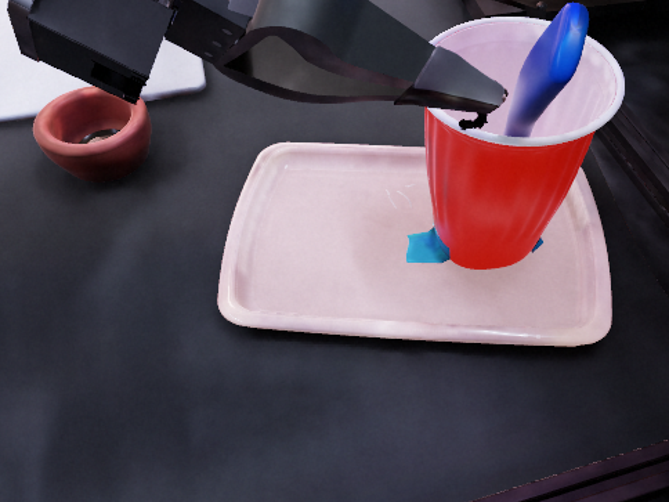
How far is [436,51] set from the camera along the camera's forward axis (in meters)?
0.155

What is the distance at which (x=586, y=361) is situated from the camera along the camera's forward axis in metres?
0.296

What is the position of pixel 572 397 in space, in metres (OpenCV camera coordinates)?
(0.124, 0.077, 0.283)

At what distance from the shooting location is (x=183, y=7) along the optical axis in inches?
5.40

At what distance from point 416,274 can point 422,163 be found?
3.59 inches

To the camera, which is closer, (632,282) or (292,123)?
(632,282)

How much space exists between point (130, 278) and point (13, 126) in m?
0.178

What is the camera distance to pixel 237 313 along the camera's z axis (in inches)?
12.37

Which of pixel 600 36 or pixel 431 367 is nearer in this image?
pixel 431 367

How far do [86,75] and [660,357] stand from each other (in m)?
0.293

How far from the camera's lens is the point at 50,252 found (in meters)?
0.371

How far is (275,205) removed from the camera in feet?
1.249

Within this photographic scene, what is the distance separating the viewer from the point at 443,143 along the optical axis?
0.271m

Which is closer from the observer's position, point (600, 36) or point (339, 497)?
point (339, 497)

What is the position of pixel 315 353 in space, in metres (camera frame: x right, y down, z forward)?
(-0.009, 0.057, 0.311)

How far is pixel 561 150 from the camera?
25.3 centimetres

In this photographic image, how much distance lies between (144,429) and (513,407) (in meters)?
0.185
